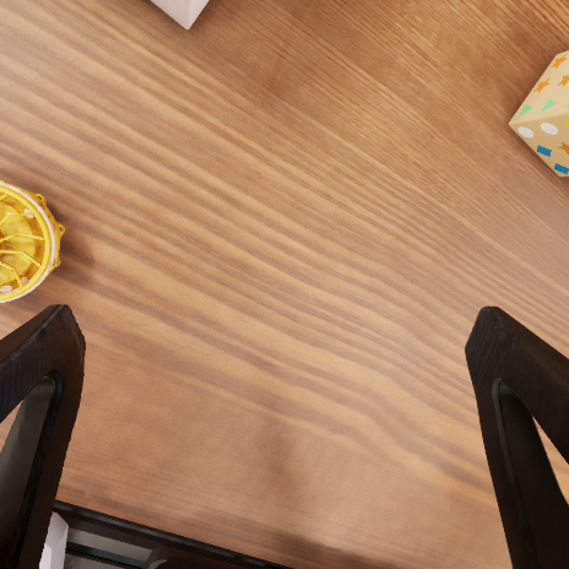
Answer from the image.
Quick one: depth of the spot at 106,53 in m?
~0.204 metres
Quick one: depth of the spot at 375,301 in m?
~0.260 metres
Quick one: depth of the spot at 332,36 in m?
~0.224 metres
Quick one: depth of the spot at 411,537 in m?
~0.300 metres
